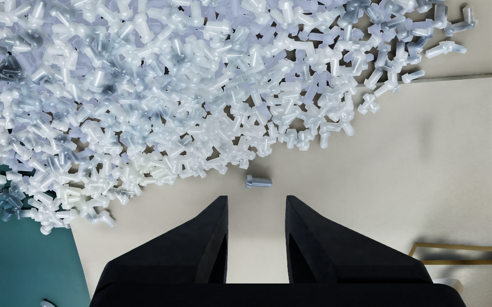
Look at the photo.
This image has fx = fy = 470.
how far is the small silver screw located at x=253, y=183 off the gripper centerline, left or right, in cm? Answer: 0.1 cm to the left.
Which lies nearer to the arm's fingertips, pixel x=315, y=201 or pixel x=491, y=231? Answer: Pixel x=315, y=201.
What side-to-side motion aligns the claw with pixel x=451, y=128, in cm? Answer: 7.2 cm to the right.
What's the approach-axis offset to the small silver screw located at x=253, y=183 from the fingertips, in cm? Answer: About 1.3 cm.
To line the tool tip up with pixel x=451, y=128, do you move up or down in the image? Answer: Up.
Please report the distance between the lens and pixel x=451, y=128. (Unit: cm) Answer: About 17.4 cm.
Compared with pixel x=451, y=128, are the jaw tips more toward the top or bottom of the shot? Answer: Bottom.
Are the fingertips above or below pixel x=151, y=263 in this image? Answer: Above.
